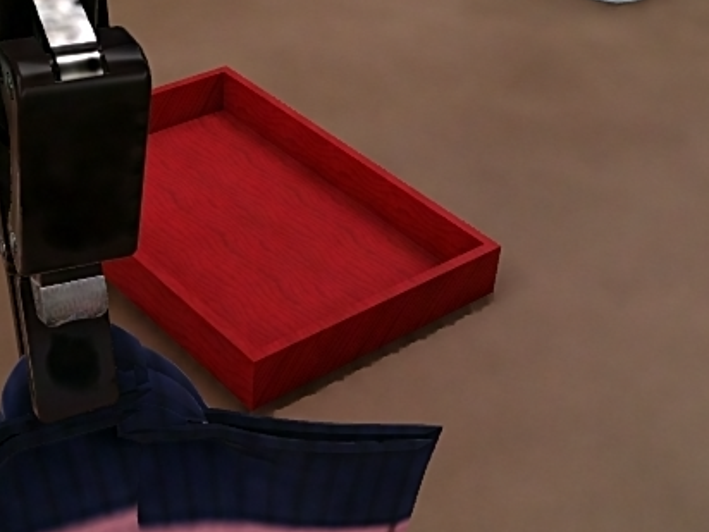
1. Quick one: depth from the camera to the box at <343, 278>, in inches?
35.5 inches
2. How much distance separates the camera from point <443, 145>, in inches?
42.0 inches
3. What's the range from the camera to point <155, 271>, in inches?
32.7 inches
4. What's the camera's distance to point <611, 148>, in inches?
42.6 inches
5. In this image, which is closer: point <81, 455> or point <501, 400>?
point <81, 455>
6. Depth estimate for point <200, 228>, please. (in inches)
36.8 inches
